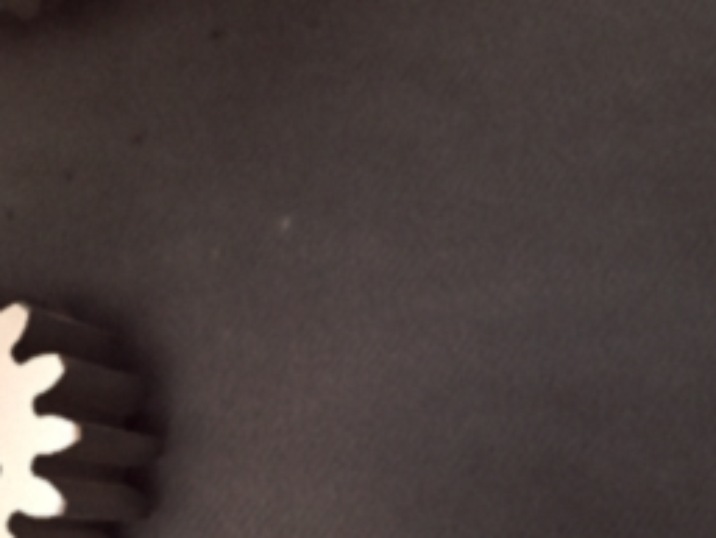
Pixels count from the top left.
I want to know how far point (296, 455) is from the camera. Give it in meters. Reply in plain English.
0.186 m from the camera.
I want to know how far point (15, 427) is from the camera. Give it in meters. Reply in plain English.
0.169 m from the camera.
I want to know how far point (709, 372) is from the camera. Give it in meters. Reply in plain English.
0.174 m from the camera.
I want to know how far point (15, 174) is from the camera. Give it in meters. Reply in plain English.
0.206 m from the camera.
